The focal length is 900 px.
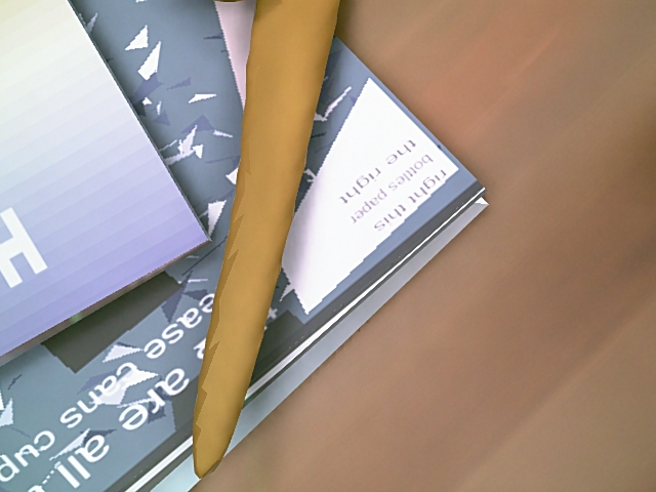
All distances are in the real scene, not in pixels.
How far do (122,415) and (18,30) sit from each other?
0.146m

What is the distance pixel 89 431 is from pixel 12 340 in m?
0.043

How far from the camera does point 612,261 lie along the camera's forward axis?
1.102ft

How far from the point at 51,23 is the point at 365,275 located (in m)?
0.148

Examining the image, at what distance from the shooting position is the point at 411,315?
13.27 inches

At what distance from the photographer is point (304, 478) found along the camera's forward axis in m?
0.335

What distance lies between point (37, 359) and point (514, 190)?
18.9 centimetres

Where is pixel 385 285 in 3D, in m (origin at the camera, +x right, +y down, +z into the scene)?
(0.022, 0.015, 0.335)

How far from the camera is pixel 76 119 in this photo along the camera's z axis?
329mm

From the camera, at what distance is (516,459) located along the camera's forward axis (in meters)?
0.333

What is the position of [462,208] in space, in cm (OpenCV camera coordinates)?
(5.1, -1.4, 33.5)

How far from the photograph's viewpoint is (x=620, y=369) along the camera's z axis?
1.094 feet

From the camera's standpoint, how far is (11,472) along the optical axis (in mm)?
333

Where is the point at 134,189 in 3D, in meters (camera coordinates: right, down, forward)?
(-0.070, -0.021, 0.326)

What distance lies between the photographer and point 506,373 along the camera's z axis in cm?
33.5

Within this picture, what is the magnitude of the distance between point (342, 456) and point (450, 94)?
14.3 cm

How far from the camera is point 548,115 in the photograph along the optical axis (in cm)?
34.0

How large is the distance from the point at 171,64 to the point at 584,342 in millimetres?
188
